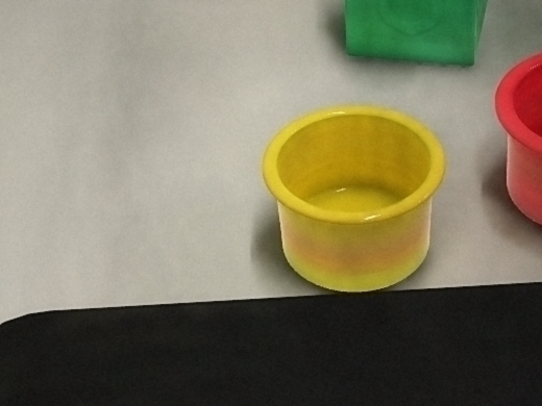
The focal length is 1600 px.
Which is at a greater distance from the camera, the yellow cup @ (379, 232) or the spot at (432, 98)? The spot at (432, 98).
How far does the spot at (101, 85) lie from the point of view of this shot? 67.1 cm.
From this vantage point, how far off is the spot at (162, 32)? 69.8 cm.
